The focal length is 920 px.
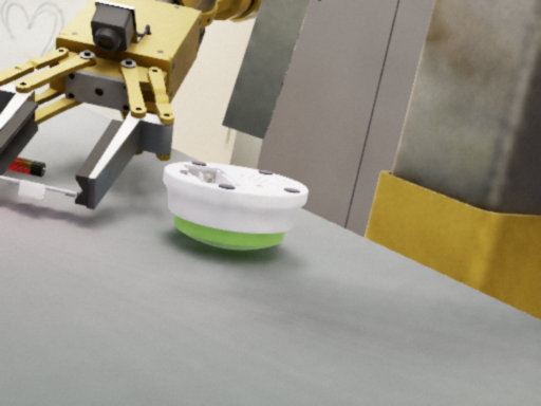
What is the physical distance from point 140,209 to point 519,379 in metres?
0.272

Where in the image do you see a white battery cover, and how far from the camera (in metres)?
(34, 188), 0.518 metres

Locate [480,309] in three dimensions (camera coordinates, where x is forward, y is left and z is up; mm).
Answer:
(535, -122, -62)

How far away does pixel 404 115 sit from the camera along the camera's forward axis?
7.833ft

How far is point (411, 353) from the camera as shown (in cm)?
43.2

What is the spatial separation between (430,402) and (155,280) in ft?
0.502

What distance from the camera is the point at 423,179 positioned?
3.043 feet

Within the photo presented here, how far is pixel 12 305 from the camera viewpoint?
38.4 cm

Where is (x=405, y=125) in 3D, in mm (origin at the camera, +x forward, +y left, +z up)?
(951, -140, 81)

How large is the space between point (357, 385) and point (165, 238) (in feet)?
0.642

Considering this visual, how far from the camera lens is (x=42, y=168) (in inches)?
24.50

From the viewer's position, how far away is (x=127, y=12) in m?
0.608

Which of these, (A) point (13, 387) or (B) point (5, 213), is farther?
(B) point (5, 213)

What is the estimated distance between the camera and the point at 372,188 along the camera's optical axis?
97.14 inches

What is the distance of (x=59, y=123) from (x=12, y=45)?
200mm

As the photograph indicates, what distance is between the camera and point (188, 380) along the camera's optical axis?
347mm

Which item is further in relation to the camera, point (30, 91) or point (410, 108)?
point (410, 108)

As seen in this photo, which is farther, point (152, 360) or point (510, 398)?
point (510, 398)

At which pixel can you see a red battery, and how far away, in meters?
(36, 167), 0.619 meters
